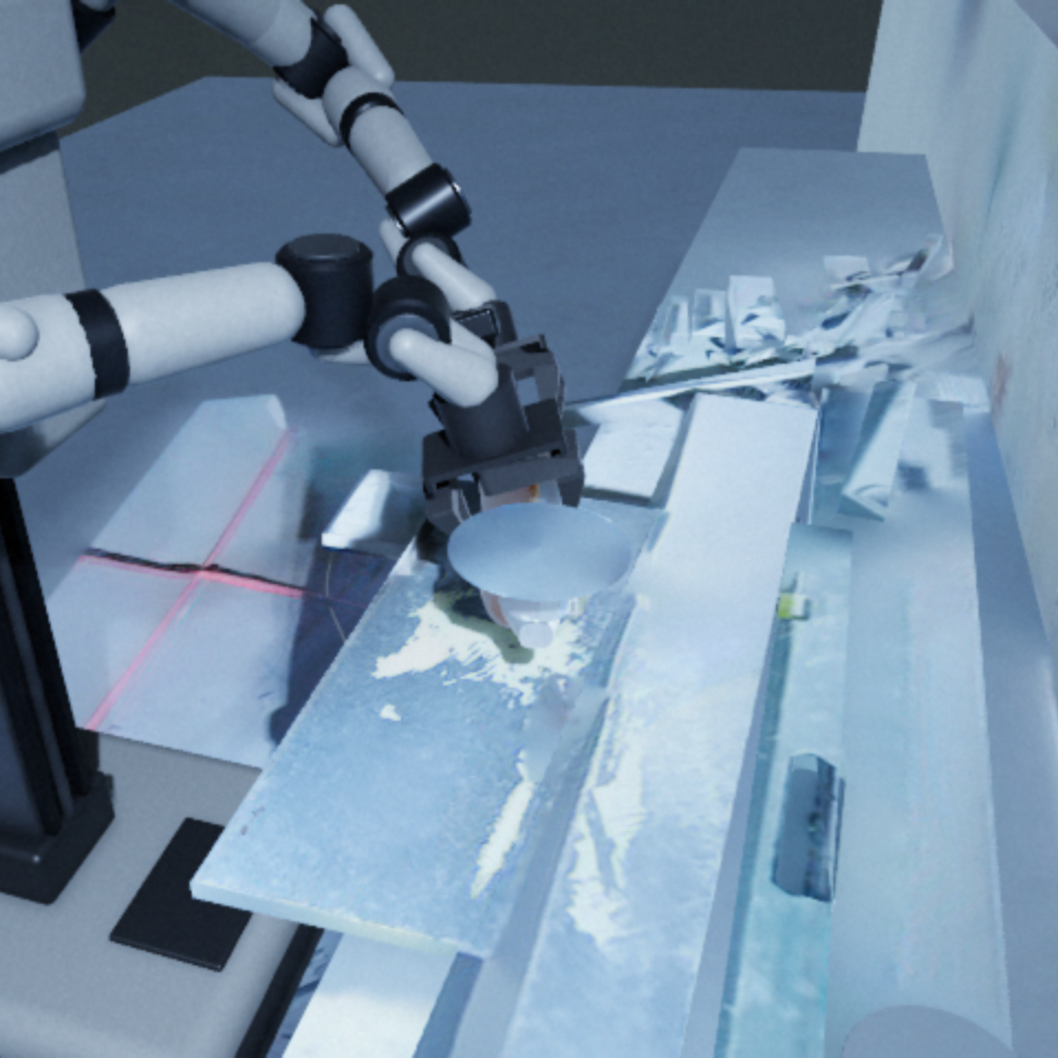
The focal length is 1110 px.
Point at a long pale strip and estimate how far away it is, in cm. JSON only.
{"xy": [631, 759], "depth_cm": 75.4}
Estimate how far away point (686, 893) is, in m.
0.659
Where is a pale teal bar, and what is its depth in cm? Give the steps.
Position in the image: (810, 644)
Edge pixels: (751, 789), (846, 797)
Size in pixels = √((846 - 751)² + (797 - 789)²) = 95 px
Actual size ≈ 6.3 cm
Distance from the camera = focal length × actual size / size in pixels = 1110 × 6.3 / 95 = 73.6 cm
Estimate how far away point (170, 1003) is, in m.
1.244
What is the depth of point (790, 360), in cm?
134.6
